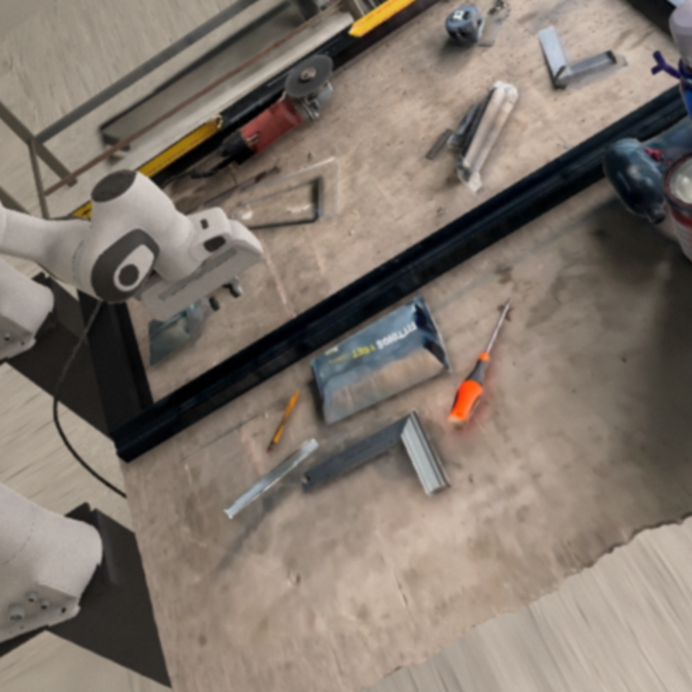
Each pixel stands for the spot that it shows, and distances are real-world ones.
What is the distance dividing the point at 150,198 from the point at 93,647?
74.5 cm

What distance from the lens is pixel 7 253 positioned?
130.8cm

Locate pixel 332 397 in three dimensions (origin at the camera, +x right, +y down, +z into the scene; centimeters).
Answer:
(-2.0, 7.5, 140.1)

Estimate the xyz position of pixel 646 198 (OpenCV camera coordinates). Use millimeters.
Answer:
(405, -199, 1313)

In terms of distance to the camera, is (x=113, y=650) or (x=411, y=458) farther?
(x=113, y=650)

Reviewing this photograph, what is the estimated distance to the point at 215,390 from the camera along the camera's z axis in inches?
59.41

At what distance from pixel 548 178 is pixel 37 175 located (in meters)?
2.179

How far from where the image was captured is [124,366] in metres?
1.641

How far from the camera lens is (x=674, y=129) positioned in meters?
1.348

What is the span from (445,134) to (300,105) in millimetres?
304

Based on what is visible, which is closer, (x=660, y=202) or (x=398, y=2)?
(x=660, y=202)

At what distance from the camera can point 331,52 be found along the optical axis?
184.5 cm

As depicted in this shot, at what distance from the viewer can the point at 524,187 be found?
1.446 meters

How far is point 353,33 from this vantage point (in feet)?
6.058

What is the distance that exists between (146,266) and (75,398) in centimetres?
75.8

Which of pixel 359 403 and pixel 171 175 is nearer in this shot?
pixel 359 403

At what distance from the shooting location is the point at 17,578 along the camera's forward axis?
4.529 feet
